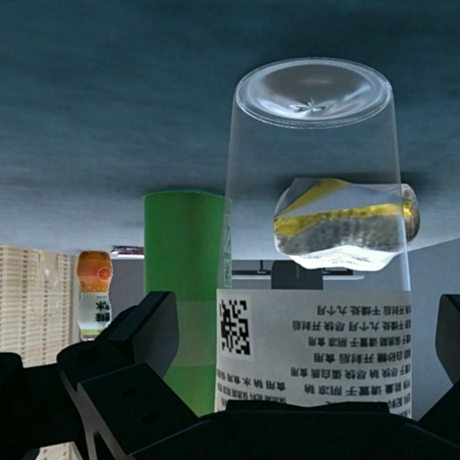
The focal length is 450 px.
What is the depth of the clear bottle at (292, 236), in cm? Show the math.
Physical span ≈ 5.6 cm
Edges: (221, 235), (406, 238)
Apparent span = √((406 − 221)² + (238 − 235)²) = 185 px
Depth = focal length × physical span / apparent span = 450 × 5.6 / 185 = 13.6 cm
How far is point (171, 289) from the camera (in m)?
0.310
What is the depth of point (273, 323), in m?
0.125
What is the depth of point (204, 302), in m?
0.314
